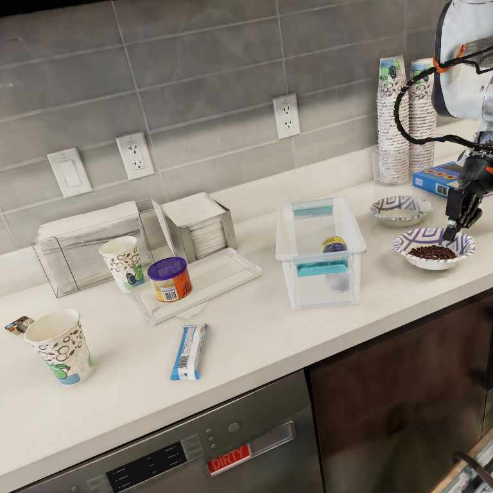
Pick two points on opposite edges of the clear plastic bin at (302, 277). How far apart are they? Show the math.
Real size ≈ 15.6 cm
Edges: (275, 257), (366, 247)
Size in pixels = √((366 − 275)² + (257 − 247)²) = 92 px
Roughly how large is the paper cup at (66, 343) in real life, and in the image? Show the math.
Real size ≈ 13.4 cm
Edges: (43, 315), (91, 374)
Size in pixels = √((91 − 43)² + (374 − 315)²) = 76 px
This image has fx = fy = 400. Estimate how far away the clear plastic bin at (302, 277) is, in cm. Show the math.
Distance = focal length × real size / size in pixels = 400 × 15.6 / 92 = 67.8 cm
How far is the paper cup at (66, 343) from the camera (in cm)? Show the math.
Distance = focal length × real size / size in pixels = 400 × 13.4 / 76 = 70.5 cm
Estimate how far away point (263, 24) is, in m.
1.041
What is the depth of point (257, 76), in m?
1.085
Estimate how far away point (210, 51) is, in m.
1.022
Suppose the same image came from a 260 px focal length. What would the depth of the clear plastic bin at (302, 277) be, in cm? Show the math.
Distance = focal length × real size / size in pixels = 260 × 15.6 / 92 = 44.1 cm
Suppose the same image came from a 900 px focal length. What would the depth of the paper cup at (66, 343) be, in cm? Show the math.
Distance = focal length × real size / size in pixels = 900 × 13.4 / 76 = 158.7 cm
